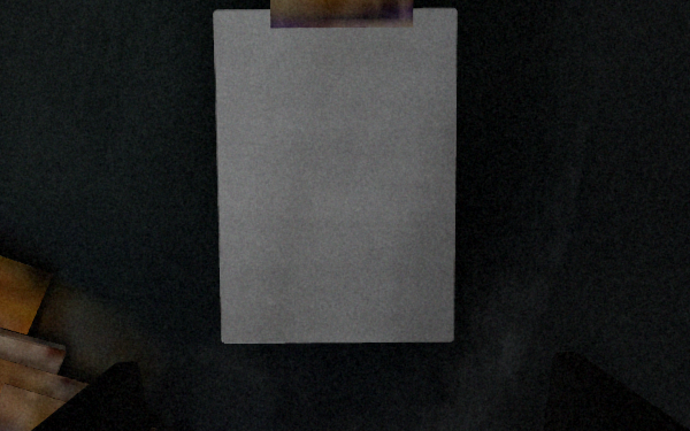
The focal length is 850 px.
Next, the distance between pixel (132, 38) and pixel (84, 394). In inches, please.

2.8 in

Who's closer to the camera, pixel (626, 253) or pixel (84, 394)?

pixel (84, 394)

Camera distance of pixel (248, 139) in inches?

5.7 in

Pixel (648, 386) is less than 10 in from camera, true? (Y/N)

Y

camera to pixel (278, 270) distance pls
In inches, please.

5.8 in

